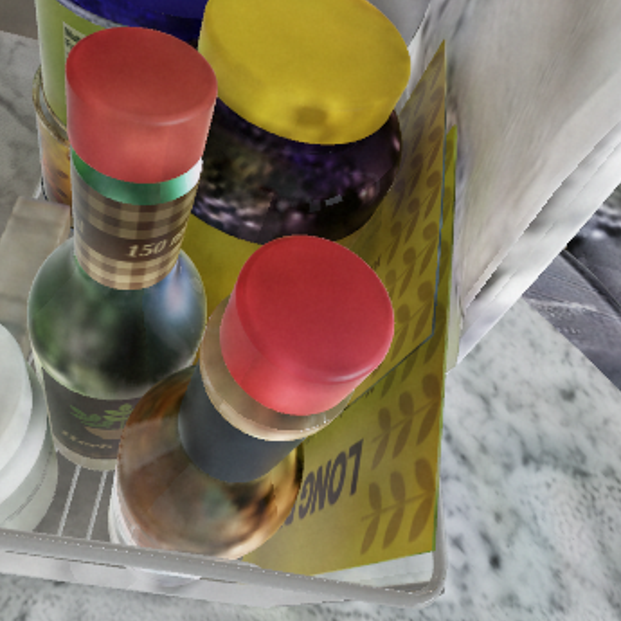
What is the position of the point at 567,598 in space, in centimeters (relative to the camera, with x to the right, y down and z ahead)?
(11.1, 12.3, 27.4)

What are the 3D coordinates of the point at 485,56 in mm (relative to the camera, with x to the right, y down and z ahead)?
(46, -70, 148)

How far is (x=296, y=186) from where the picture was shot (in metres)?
0.141

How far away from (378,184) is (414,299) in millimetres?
42

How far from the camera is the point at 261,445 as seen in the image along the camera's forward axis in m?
0.096

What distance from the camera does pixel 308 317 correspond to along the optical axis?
76mm

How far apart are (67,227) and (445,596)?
23.3 centimetres

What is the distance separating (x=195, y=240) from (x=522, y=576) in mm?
215

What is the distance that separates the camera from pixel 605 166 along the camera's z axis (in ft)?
0.274

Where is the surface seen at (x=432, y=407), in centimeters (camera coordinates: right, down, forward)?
(2.2, 1.7, 11.1)

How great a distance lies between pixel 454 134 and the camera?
146 millimetres

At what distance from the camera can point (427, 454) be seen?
0.108 metres

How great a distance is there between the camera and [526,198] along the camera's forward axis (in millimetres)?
96

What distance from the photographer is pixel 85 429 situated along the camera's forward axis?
17.4 centimetres

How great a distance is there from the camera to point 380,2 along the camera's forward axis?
0.167 metres

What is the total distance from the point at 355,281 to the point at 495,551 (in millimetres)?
232
